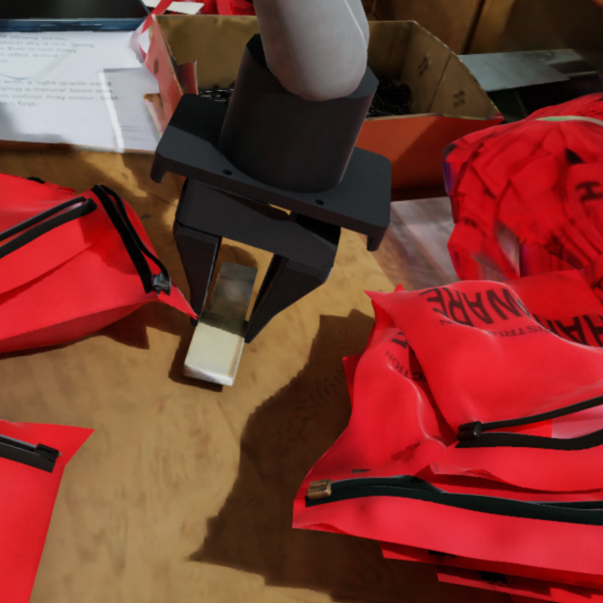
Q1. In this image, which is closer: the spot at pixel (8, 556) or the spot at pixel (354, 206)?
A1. the spot at pixel (8, 556)

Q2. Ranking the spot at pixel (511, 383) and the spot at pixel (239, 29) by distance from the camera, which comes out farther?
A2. the spot at pixel (239, 29)

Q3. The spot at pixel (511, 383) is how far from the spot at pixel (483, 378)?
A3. 0.01 metres

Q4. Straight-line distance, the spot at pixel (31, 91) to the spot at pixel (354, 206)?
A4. 0.32 metres

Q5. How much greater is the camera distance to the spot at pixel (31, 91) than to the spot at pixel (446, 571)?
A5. 0.28 metres

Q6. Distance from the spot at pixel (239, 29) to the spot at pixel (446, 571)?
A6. 0.42 metres

